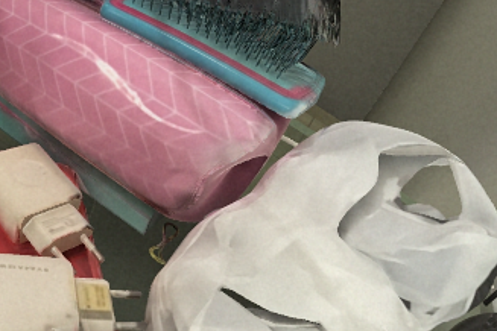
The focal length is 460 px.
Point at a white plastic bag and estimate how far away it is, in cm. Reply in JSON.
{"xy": [362, 299], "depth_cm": 22.7}
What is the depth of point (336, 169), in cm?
23.9
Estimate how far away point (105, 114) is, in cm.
22.9
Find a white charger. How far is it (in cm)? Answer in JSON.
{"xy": [6, 330], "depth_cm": 17.6}
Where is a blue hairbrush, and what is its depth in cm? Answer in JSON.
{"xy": [250, 63], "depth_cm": 22.2}
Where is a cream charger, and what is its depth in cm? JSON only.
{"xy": [12, 201], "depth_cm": 22.5}
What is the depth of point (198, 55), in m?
0.218
